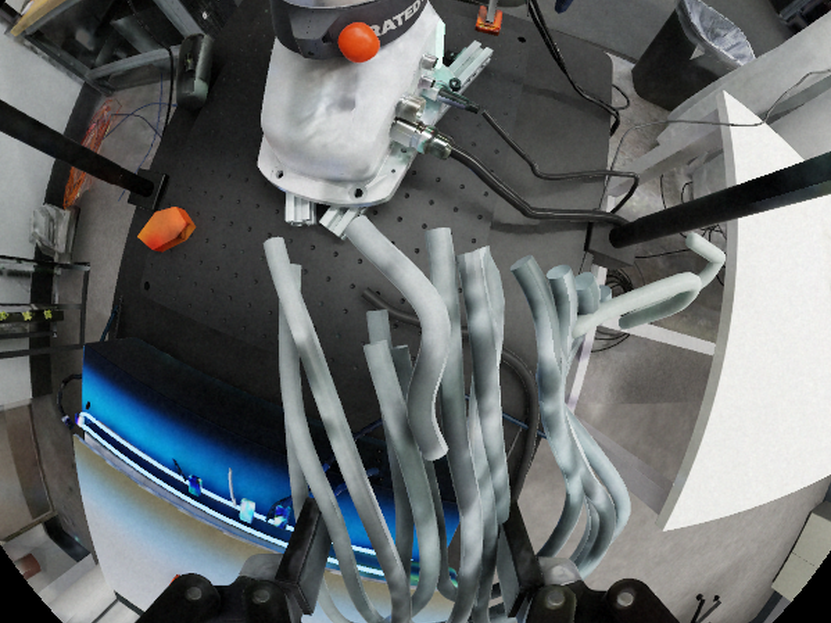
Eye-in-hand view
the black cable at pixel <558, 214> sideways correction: Right: 136 mm
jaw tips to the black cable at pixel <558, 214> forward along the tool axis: 218 mm
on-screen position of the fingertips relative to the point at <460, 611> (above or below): Above
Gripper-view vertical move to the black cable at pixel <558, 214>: Up
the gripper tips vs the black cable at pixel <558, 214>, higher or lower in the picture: Lower
